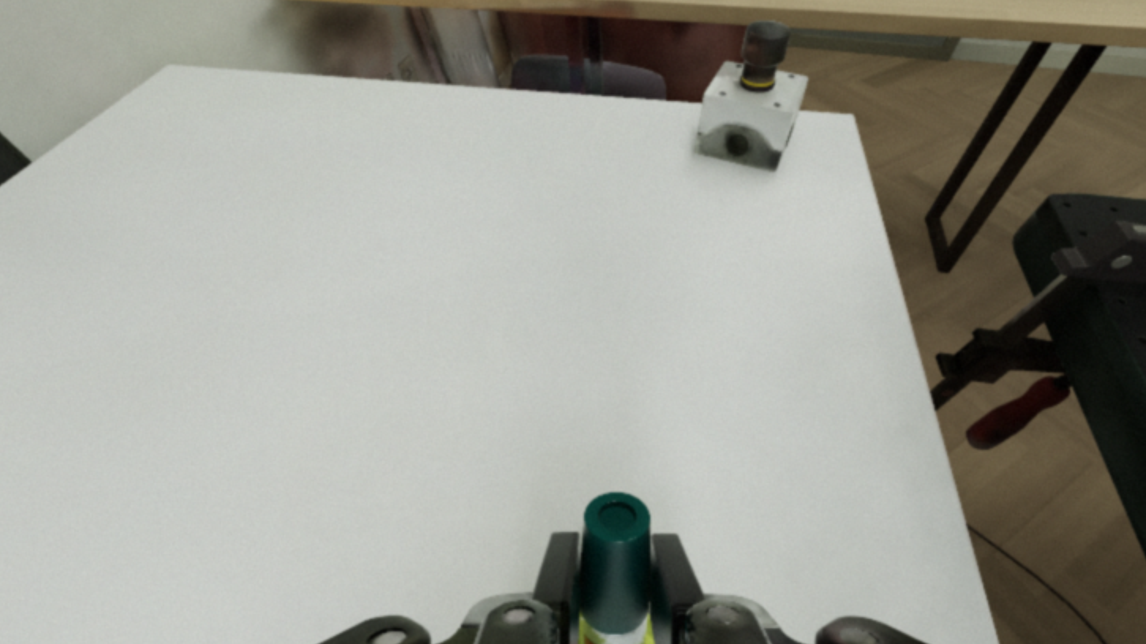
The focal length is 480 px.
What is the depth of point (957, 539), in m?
0.265
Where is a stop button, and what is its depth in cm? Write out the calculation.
Pixel: (733, 109)
Endpoints: (713, 80), (800, 106)
Apparent size = √((800 − 713)² + (106 − 80)²) = 91 px
Real size ≈ 8.2 cm
Depth = focal length × real size ÷ apparent size = 480 × 8.2 ÷ 91 = 43.3 cm
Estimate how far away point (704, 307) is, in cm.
36.0
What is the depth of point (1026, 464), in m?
1.054
